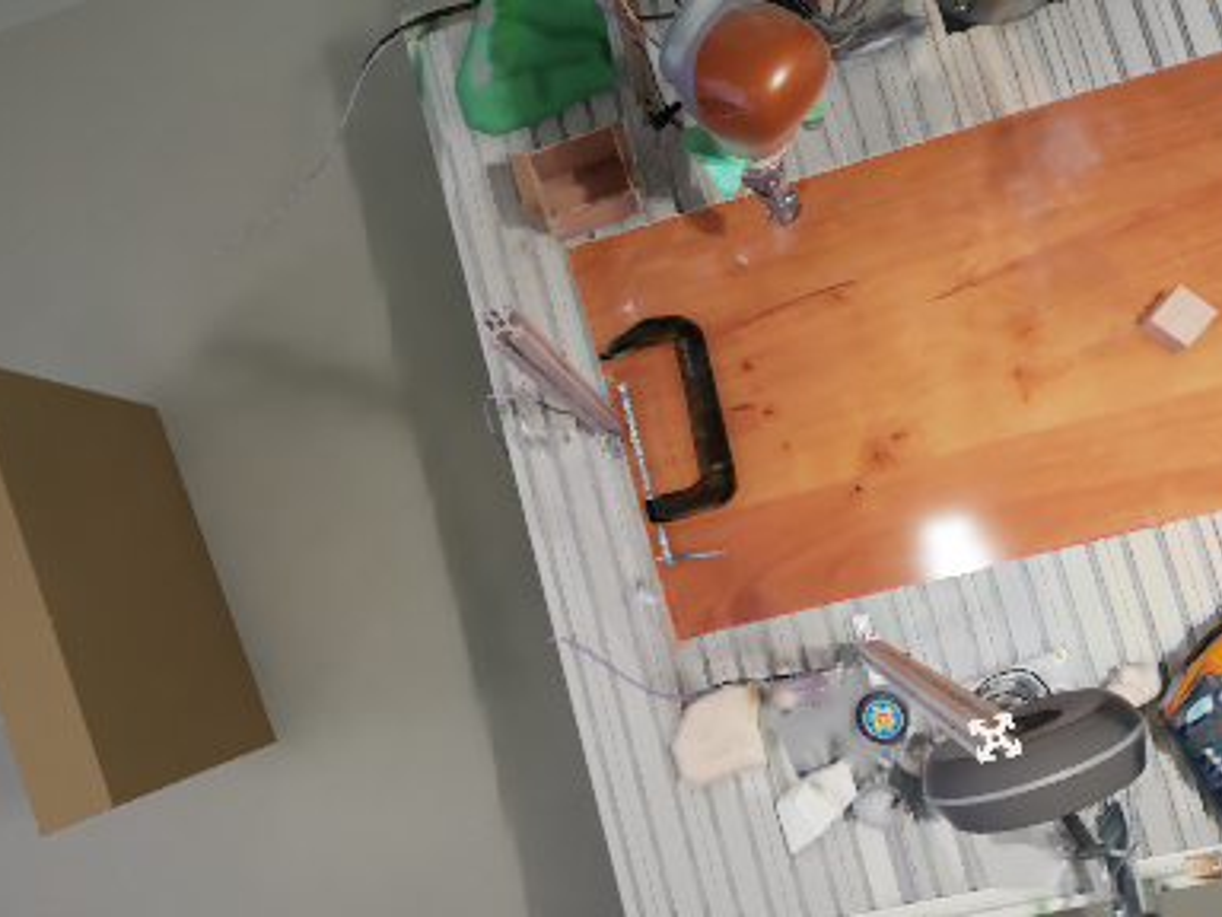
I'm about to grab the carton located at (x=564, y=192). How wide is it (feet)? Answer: 0.5 ft
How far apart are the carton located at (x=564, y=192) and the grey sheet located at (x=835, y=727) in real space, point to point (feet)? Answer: 2.8 ft
